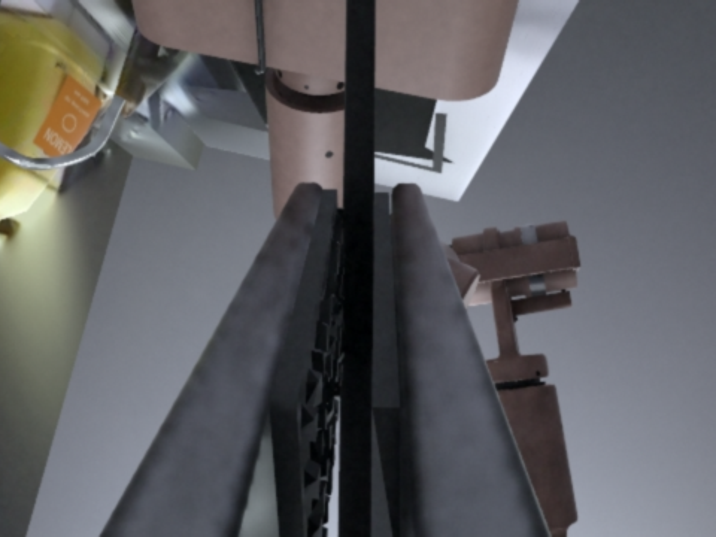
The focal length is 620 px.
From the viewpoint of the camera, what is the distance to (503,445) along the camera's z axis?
0.128 ft

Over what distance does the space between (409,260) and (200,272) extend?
1.318 meters

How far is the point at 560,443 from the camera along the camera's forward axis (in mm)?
554

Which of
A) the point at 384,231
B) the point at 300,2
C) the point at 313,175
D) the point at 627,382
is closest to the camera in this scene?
the point at 384,231

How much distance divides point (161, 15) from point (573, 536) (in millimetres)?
1302

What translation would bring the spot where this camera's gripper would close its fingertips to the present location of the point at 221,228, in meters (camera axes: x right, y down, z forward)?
(-0.295, -0.085, 1.253)

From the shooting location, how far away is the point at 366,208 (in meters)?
0.096

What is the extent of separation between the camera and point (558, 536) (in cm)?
53.5

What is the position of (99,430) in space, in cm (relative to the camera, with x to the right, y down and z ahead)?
(-54.2, 33.9, 130.6)

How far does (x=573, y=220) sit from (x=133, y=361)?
3.217 ft

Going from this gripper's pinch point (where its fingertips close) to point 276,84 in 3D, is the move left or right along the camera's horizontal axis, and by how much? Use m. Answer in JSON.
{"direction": "left", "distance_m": 0.037}

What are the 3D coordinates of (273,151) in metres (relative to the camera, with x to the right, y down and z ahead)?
(-0.040, -0.055, 0.293)

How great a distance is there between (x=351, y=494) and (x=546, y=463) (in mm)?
497

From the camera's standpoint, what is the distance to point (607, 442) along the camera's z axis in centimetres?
127.4

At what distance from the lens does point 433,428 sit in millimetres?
40

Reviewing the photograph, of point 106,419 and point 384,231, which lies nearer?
point 384,231

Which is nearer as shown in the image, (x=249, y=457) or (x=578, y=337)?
(x=249, y=457)

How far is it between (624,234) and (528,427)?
902 mm

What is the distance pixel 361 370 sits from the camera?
94 mm

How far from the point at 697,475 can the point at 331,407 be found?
1437mm

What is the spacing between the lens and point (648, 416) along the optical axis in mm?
1277

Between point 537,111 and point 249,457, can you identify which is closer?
point 249,457

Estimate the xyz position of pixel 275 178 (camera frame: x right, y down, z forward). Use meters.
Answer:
(-0.041, -0.044, 0.307)

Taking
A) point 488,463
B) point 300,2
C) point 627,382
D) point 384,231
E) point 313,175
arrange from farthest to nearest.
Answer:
point 627,382, point 313,175, point 300,2, point 384,231, point 488,463

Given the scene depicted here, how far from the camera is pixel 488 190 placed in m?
1.339

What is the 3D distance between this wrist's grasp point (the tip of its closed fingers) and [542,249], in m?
0.487

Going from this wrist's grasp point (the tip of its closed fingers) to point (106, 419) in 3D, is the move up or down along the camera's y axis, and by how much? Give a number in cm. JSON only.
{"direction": "down", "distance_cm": 31.8}
